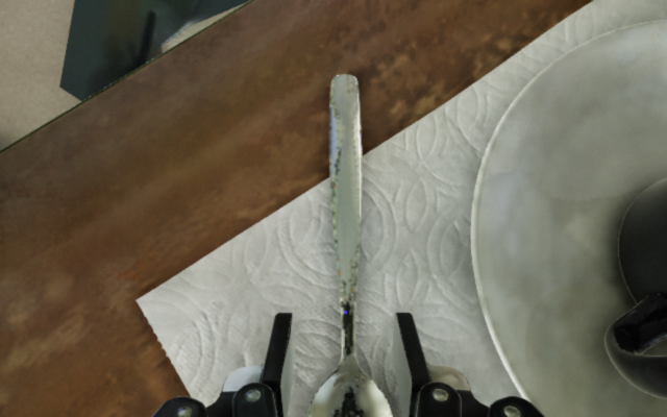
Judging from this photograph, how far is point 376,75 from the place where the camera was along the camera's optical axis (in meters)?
0.23

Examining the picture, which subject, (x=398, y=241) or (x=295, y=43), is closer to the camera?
(x=398, y=241)

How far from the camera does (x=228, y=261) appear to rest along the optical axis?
20.4cm

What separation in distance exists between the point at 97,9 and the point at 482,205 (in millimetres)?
1307

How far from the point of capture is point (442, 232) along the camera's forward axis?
208 millimetres

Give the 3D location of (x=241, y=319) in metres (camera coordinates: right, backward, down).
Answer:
(-0.043, -0.199, 0.051)

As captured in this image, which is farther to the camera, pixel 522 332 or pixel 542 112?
pixel 542 112

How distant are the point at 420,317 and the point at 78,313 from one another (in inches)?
6.33

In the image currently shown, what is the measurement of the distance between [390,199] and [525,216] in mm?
63

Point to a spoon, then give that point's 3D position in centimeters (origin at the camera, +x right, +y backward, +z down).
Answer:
(352, 388), at (0.9, -19.0, 8.0)

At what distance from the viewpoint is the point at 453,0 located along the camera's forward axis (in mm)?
240

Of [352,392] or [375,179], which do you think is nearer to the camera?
[352,392]

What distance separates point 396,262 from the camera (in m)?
0.20

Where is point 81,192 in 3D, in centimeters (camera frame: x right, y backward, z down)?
(-12.7, -21.6, -0.8)

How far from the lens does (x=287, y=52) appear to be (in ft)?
0.77

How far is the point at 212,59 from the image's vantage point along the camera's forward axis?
233mm

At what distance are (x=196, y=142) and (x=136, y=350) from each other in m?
0.10

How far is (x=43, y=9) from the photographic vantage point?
1.16 metres
